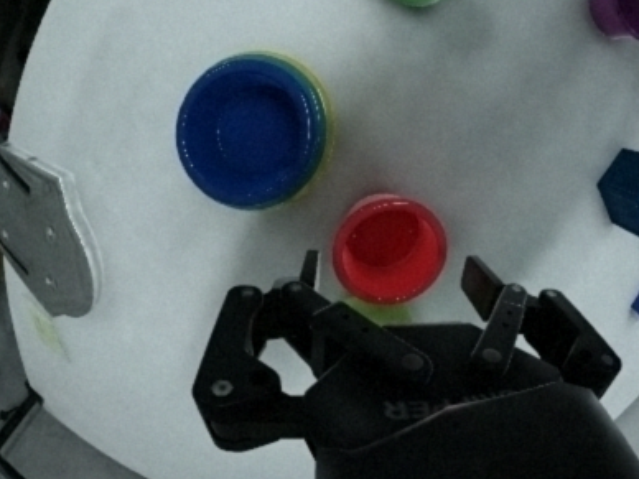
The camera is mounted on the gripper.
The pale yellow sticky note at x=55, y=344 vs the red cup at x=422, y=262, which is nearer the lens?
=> It's the red cup.
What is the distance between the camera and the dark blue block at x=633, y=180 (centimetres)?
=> Roughly 14.1 centimetres.
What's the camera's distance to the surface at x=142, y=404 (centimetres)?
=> 32.4 centimetres, roughly.
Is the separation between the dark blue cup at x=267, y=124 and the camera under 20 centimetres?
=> yep
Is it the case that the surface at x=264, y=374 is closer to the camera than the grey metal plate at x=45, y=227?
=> yep
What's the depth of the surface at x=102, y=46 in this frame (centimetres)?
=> 16.1 centimetres or so.
